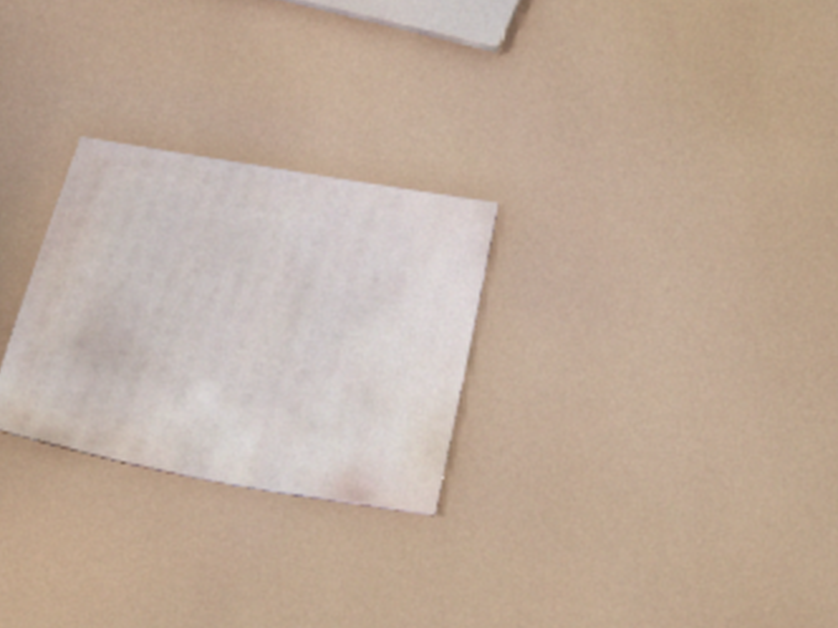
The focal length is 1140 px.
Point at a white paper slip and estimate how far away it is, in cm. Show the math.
Position in the image: (374, 293)
Edges: (28, 288), (466, 361)
Size in the image = sqrt((466 - 28)^2 + (361 - 288)^2) = 444 px
True size: about 10.9 cm
Distance = focal length * true size / size in the image = 1140 * 10.9 / 444 = 28.0 cm
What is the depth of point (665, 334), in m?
0.269
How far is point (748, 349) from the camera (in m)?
0.266
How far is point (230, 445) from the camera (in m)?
0.258
